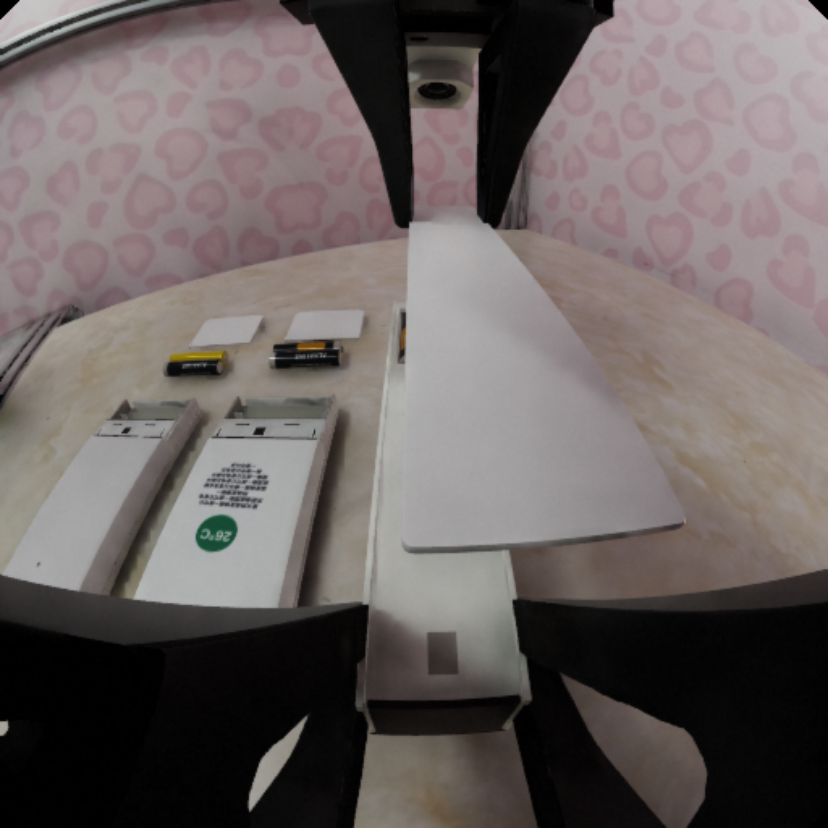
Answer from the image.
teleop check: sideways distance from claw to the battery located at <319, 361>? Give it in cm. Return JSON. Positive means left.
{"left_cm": 6.0}
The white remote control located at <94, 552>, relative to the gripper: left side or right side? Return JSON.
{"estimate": "left"}
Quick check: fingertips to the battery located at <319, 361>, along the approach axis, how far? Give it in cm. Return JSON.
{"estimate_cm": 15.0}
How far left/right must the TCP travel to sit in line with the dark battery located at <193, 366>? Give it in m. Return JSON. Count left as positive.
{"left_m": 0.143}
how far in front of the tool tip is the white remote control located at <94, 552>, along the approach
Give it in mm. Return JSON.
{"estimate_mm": 35}
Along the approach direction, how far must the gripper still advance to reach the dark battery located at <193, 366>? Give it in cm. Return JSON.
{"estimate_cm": 14.5}
